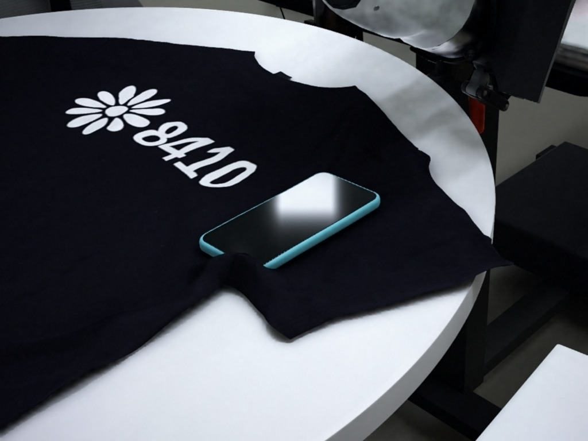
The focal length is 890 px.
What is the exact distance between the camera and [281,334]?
2.033ft

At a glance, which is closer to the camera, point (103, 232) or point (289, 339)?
point (289, 339)

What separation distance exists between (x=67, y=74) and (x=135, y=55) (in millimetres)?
83

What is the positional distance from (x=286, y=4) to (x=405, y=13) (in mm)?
535

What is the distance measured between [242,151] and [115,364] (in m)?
0.291

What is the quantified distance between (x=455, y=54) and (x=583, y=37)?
205 millimetres

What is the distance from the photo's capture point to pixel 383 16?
0.704m

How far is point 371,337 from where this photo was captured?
0.610 metres

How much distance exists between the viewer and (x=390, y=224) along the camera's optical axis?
0.717m

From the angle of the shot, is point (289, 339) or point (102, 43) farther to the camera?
point (102, 43)

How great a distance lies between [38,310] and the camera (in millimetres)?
653

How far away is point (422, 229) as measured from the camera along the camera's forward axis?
706 mm

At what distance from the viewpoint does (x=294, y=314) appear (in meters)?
0.618

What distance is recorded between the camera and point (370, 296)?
2.085ft

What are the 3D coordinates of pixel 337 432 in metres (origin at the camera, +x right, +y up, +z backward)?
(0.027, -0.128, -0.541)

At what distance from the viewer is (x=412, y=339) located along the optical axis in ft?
1.988

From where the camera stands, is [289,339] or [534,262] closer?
[289,339]

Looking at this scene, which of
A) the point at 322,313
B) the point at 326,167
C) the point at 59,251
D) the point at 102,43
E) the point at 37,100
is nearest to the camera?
the point at 322,313

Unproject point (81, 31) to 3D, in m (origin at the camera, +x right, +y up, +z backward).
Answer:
(-0.273, 0.243, -1.147)

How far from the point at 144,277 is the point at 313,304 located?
138 millimetres

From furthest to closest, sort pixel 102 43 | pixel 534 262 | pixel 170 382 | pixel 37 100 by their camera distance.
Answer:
pixel 534 262
pixel 102 43
pixel 37 100
pixel 170 382

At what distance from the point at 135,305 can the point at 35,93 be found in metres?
0.425

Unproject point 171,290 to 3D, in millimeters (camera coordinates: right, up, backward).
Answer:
(-90, -52, -658)
